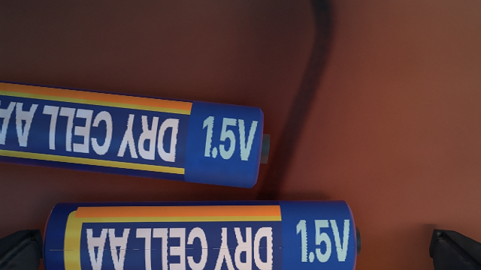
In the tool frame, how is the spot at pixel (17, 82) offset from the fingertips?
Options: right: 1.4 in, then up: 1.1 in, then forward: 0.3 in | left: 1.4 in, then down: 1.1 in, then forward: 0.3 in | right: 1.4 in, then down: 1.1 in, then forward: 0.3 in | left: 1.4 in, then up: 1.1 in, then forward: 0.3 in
left: 1.4 in, then up: 1.1 in, then forward: 0.3 in
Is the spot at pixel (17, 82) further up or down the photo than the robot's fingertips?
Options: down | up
up
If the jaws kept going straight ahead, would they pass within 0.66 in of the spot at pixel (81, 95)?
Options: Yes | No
No
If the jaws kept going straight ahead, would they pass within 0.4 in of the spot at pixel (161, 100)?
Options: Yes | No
No
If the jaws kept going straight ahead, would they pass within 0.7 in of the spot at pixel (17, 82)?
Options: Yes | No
No
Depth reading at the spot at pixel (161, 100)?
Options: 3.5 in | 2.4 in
3.5 in
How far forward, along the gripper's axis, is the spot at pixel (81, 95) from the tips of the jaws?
0.2 in
